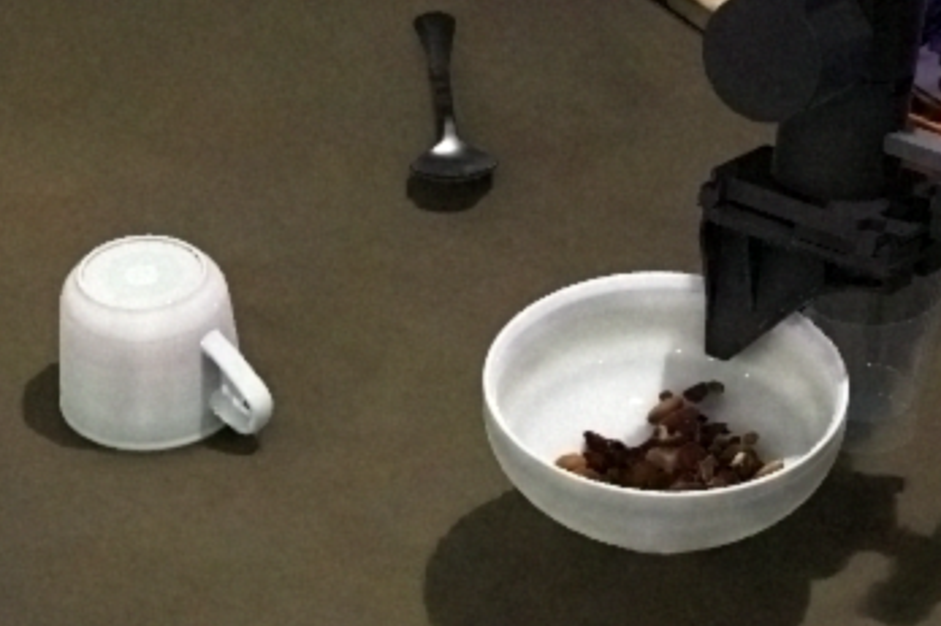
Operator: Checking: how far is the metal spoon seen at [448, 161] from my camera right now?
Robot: 2.33 metres
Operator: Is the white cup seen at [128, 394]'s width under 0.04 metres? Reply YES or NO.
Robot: NO
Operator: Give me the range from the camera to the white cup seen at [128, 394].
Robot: 2.12 metres
